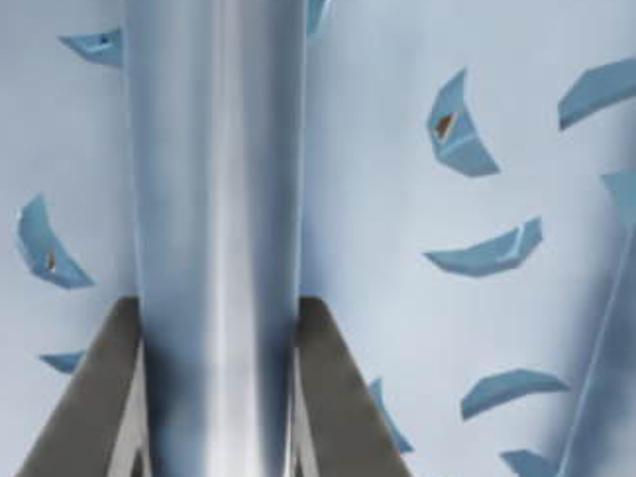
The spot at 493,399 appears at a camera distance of 14.4 cm.
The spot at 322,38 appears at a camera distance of 11.4 cm.
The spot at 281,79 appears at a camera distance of 10.2 cm.
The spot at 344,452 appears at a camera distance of 10.3 cm.
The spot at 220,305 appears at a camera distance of 11.2 cm.
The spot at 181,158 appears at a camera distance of 10.3 cm.
